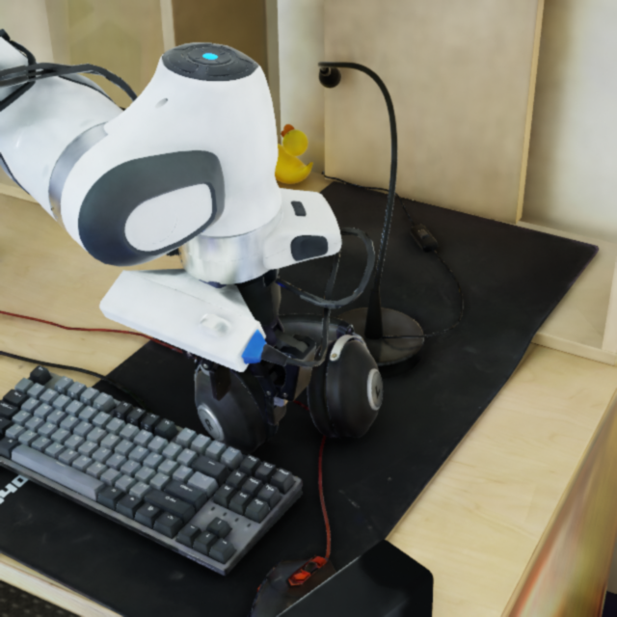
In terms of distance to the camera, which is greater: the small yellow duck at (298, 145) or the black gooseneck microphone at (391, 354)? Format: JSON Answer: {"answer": "small yellow duck"}
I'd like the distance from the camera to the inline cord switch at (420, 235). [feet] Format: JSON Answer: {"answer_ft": 5.0}
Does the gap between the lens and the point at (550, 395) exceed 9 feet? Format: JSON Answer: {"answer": false}
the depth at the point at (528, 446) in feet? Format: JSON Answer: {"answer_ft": 4.0}
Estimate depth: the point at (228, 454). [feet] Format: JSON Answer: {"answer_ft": 3.8}
